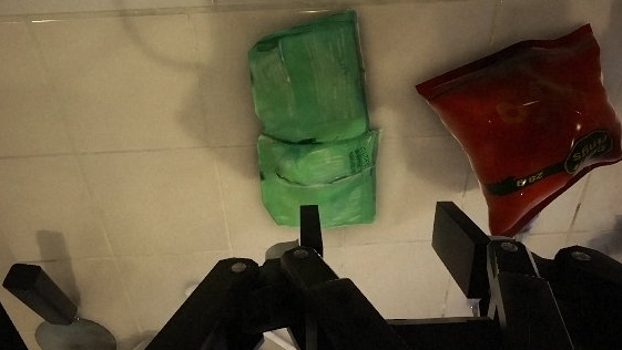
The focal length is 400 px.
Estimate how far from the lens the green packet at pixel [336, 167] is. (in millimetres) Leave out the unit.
322
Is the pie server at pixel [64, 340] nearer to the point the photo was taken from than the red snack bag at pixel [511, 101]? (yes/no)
no
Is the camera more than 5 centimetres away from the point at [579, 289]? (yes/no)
yes
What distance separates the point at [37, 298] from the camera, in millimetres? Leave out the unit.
320
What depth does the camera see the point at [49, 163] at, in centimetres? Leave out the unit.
33.1
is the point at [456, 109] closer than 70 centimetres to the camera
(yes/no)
yes
